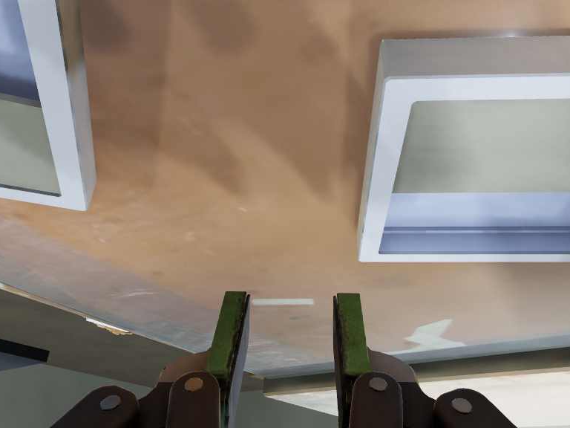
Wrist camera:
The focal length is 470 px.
left/right + up/down from the gripper axis to the point at (405, 114) Answer: 3.5 cm right, 6.8 cm up
left/right + up/down from the gripper axis to the point at (16, 148) Answer: 9.5 cm left, 5.3 cm up
left/right + up/down from the gripper axis to the point at (9, 111) Answer: 8.7 cm left, 6.8 cm up
So how far away from us is the point at (16, 148) in this picture? Answer: ~16.2 cm
How much more forward travel do the fingers need to be level with the point at (405, 114)? Answer: ~1.0 cm
How much more must the gripper move forward for its fingers to be level with the point at (9, 111)? Answer: ~1.4 cm
